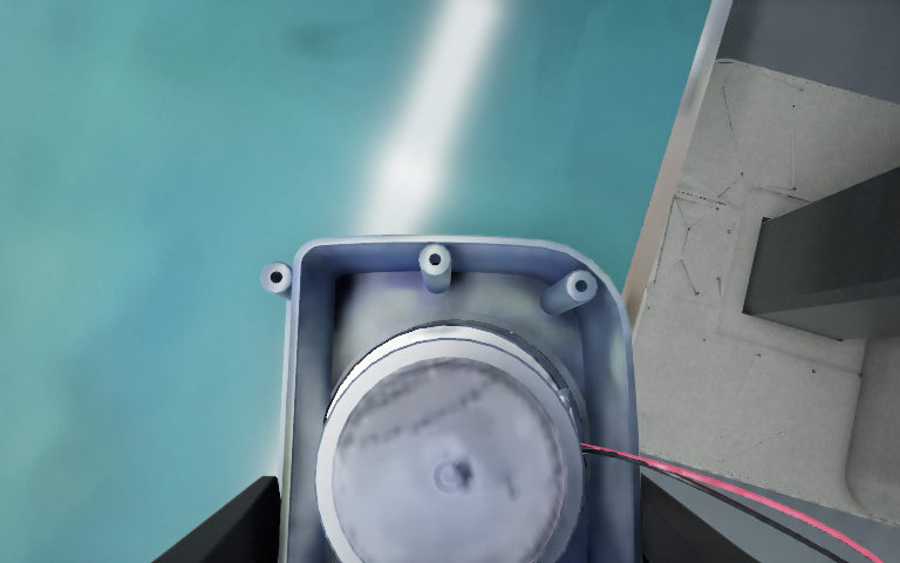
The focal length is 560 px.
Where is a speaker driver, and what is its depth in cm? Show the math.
Position in the image: (437, 472)
Edges: (318, 442), (580, 442)
Span in pixels = 580 - 318 = 262 px
True span ≈ 4.4 cm
Depth = focal length · true span / span in pixels = 560 · 4.4 / 262 = 9.4 cm
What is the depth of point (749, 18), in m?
0.973
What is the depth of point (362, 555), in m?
0.089
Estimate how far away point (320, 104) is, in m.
0.155
